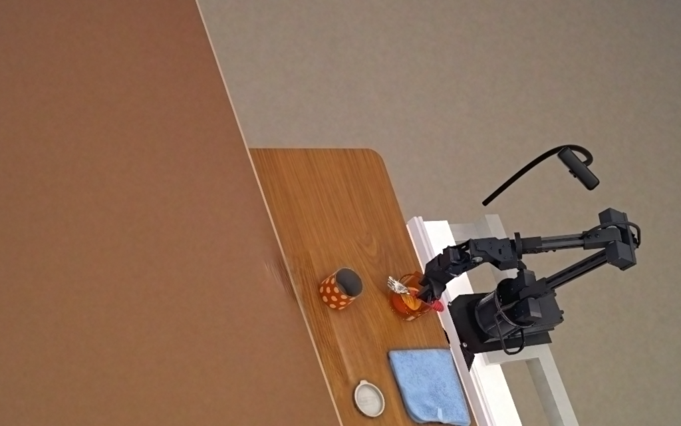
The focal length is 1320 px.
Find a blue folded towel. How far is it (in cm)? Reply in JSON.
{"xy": [445, 398], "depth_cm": 248.6}
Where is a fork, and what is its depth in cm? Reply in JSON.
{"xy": [400, 287], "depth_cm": 251.5}
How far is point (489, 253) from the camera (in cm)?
235.1
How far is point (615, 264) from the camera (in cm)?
234.8
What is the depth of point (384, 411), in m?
2.410
